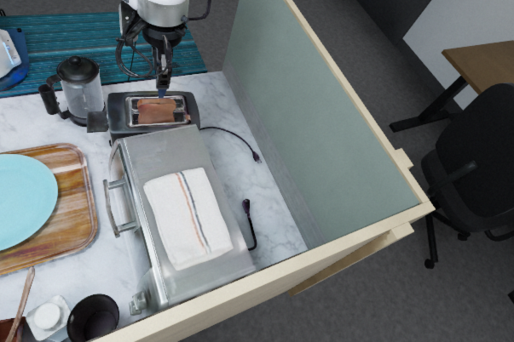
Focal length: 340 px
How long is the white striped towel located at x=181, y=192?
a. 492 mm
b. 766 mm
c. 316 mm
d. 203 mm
d
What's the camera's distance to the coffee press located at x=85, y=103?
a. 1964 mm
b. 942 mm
b
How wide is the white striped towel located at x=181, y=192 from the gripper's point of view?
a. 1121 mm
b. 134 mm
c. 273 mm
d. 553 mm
b
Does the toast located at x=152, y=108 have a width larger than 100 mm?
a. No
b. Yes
a
